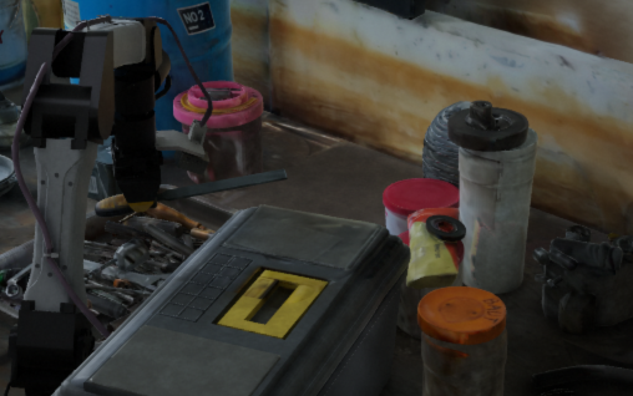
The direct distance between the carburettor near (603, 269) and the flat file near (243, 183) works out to 52 cm.
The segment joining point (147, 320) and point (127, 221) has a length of 60 cm.
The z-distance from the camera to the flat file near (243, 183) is 181 cm.
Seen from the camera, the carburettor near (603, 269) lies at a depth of 163 cm.
